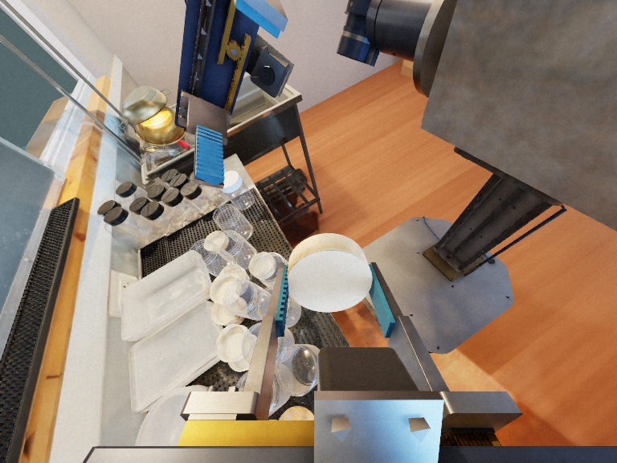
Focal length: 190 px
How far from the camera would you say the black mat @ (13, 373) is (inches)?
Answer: 11.4 in.
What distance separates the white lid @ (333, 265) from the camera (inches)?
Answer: 5.1 in.
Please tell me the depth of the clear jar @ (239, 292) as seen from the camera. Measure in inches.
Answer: 15.4 in.
